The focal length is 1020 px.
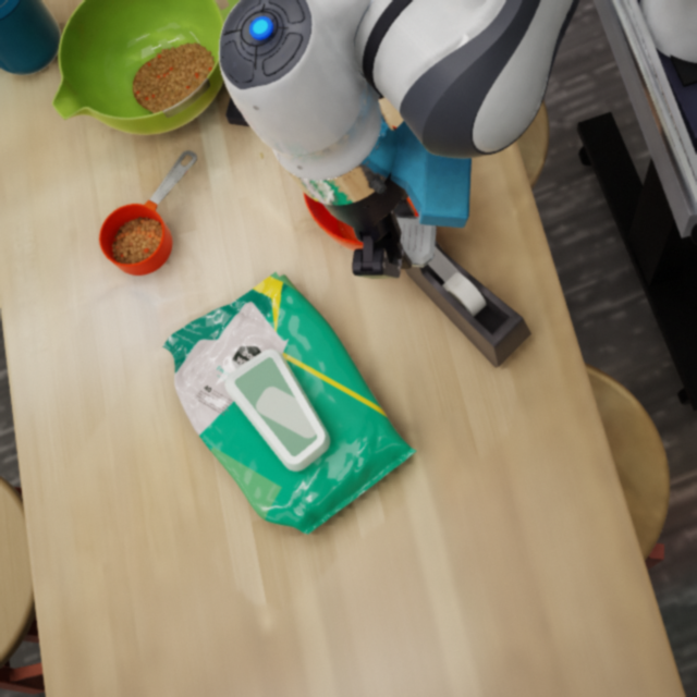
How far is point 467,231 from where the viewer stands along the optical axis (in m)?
1.097

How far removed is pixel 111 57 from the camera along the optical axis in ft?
3.924

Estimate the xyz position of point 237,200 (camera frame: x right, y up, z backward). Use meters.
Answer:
(-0.124, 0.166, -1.145)

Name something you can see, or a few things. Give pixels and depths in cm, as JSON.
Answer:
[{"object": "green wet wipes pack", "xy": [260, 427], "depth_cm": 101.3}, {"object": "small red measuring cup", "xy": [137, 247], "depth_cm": 113.8}, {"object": "tape roll", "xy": [474, 305], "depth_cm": 102.1}]

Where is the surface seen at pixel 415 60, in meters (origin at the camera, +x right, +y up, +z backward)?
(0.043, 0.185, -0.658)

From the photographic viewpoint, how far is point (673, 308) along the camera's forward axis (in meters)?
1.917

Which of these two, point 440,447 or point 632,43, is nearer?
point 440,447

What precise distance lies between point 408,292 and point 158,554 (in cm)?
37.7

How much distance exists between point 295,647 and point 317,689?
45mm

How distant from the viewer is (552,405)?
1032 mm

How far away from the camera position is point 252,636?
3.305ft

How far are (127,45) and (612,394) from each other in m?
0.745

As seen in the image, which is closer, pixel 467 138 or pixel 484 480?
pixel 467 138

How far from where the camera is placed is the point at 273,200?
1.139m

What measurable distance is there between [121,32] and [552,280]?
1.898ft

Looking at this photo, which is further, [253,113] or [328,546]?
[328,546]

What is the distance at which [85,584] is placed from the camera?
1045mm

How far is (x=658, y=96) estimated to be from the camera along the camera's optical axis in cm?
114.0
